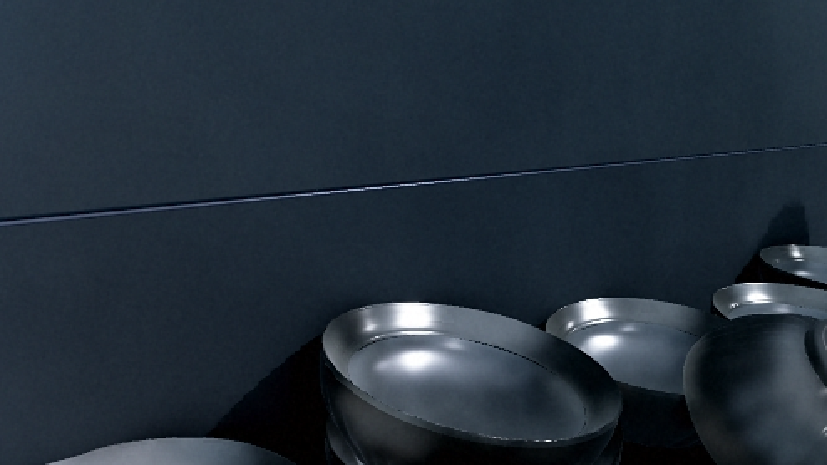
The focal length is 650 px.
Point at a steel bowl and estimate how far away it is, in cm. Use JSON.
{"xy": [439, 383], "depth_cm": 28.3}
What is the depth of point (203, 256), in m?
0.23
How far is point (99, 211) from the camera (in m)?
0.21
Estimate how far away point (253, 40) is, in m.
0.23
